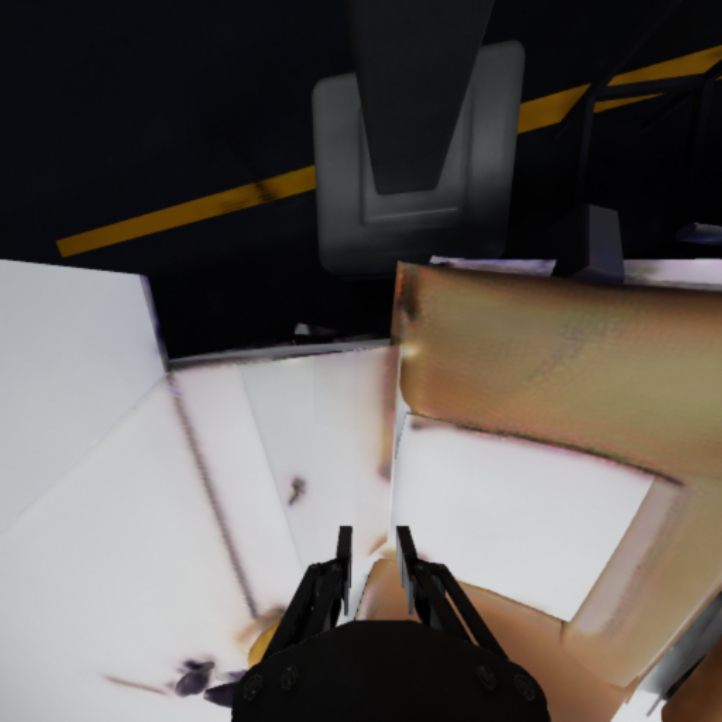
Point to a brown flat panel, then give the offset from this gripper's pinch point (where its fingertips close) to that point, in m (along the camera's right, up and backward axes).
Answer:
(545, 332), offset (0.140, 0.134, -0.042)

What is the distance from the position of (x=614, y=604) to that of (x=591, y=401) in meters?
0.231

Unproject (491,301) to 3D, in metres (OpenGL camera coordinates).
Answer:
(0.110, 0.051, -0.181)

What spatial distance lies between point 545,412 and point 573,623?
0.860ft

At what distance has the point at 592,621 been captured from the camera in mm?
231

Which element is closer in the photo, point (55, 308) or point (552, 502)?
point (552, 502)

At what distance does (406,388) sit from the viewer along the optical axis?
0.752 ft

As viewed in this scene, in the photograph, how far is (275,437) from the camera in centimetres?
26.4

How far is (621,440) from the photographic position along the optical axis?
0.184m

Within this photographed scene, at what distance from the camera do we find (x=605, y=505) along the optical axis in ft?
0.669

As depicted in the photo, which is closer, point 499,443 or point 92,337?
point 499,443

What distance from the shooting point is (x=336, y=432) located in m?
0.243

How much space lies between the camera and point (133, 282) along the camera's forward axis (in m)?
0.252

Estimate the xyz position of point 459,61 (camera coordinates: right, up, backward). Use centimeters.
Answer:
(12.4, 37.9, -27.2)

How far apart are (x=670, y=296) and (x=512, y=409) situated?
0.415 feet

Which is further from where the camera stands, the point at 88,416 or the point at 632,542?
the point at 88,416

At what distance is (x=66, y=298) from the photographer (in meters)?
0.273

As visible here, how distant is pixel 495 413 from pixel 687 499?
0.168 meters
